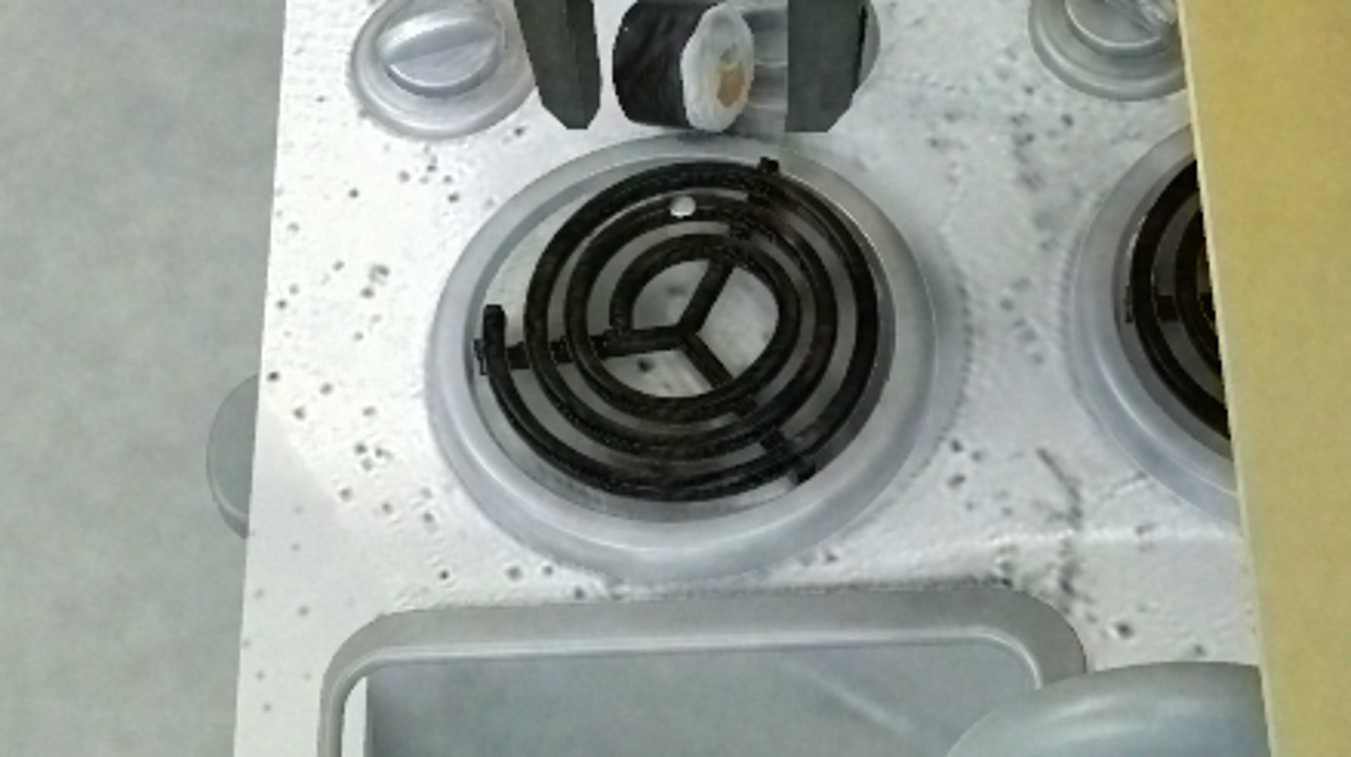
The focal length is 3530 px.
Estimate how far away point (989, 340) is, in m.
0.92
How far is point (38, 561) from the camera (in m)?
1.62
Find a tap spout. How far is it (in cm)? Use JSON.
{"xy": [1103, 733], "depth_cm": 64.2}
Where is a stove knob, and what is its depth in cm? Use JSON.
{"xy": [432, 50], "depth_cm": 98.3}
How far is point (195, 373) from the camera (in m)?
1.67
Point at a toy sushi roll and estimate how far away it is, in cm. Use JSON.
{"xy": [690, 66], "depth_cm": 93.7}
